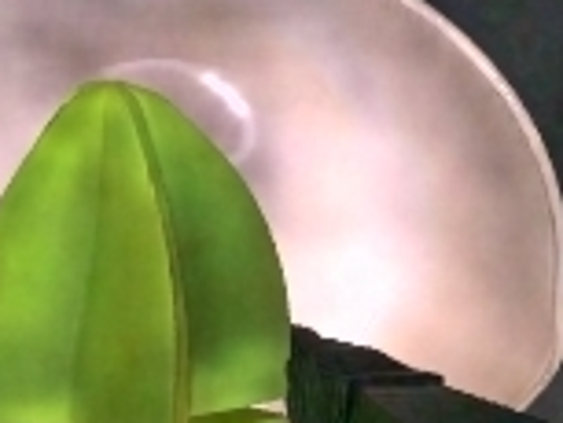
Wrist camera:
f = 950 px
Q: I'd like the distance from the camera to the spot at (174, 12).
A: ~15.1 cm.
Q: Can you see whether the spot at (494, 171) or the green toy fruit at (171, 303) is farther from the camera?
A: The spot at (494, 171).
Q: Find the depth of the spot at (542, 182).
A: ~14.1 cm.
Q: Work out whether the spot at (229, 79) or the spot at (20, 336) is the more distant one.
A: The spot at (229, 79).
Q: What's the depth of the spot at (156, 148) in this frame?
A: ~12.3 cm.
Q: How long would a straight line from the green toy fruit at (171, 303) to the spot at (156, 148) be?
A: ~2.2 cm.
